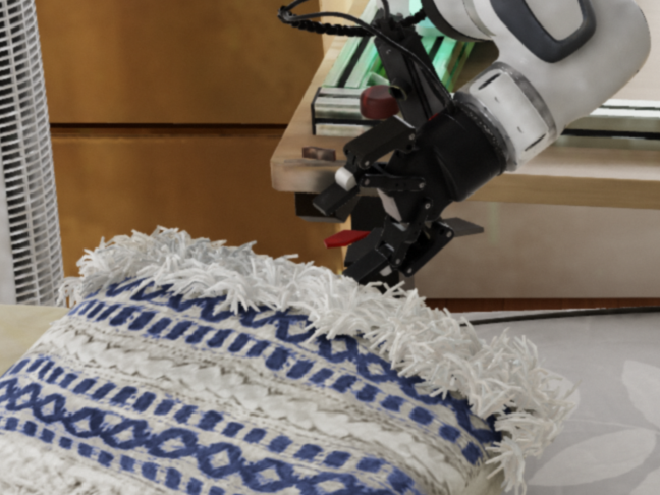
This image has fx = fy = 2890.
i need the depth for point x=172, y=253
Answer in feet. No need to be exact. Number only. 8
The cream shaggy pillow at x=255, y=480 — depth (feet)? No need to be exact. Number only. 7
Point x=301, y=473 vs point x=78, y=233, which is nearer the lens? point x=301, y=473
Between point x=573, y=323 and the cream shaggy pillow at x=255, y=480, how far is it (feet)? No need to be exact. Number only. 2
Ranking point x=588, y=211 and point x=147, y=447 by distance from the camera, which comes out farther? point x=588, y=211
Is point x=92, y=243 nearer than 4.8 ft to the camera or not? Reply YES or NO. NO
